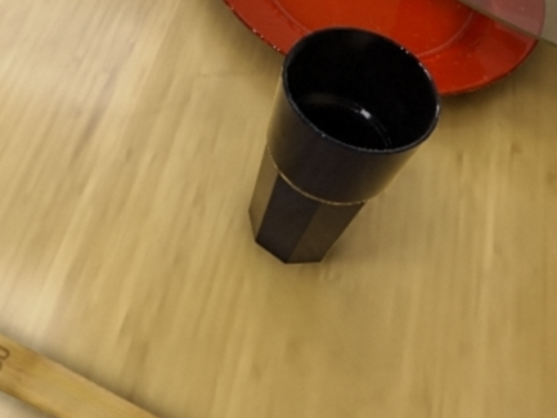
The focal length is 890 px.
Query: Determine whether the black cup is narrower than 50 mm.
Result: No
